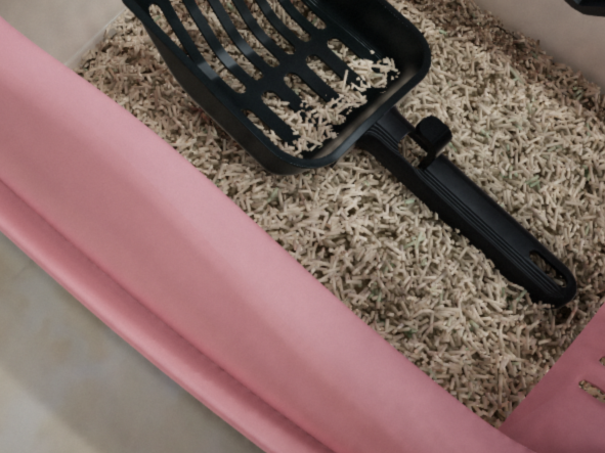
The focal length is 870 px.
[request] Which one is more in the foreground, the surface at (25, 192) or the black litter scoop at pixel (445, 195)?
[reply] The surface at (25, 192)
[request] Work out how far the surface at (601, 421) is from the camera's viewpoint. Don't use digits.
[reply] Two hundred sixty-six millimetres
[request] Work out how far the surface at (20, 154) is from the camera's viewpoint. Don't use digits.
[reply] Two hundred sixty-nine millimetres
[request] Using depth, how far is the surface at (25, 192) from the black litter scoop at pixel (445, 195)? Don't use digits.
[reply] One hundred seventy-four millimetres
[request] How far from the camera would you say the surface at (285, 197) is? Don't use digits.
[reply] Three hundred seventy-four millimetres
